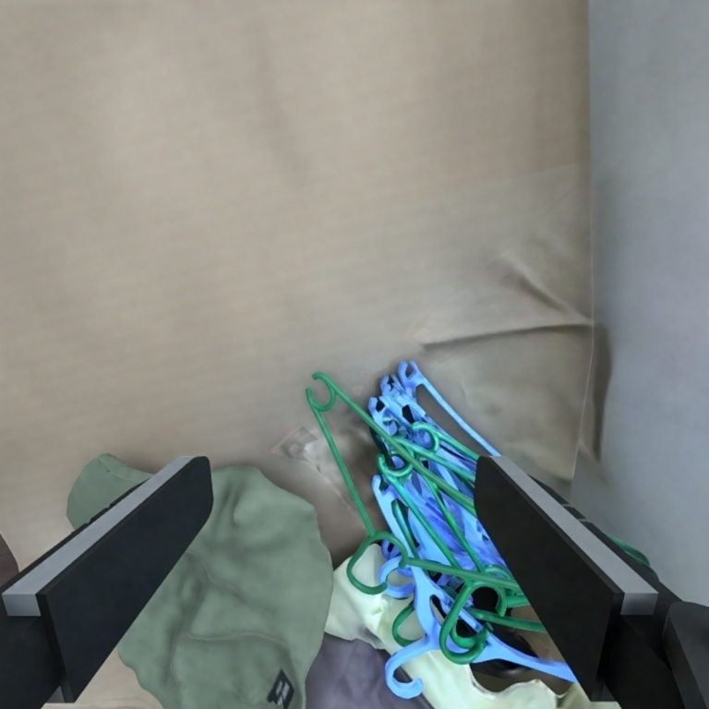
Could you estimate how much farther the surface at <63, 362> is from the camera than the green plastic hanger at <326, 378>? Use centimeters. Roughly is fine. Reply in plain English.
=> 5 cm more distance.
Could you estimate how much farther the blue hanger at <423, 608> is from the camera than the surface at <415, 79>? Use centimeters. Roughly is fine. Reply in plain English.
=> 4 cm more distance.
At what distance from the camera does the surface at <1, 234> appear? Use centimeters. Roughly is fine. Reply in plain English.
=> 26 cm.
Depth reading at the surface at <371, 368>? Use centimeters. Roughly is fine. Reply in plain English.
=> Maybe 28 cm.
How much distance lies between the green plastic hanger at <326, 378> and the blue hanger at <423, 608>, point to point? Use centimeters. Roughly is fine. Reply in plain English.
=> That's roughly 30 cm.
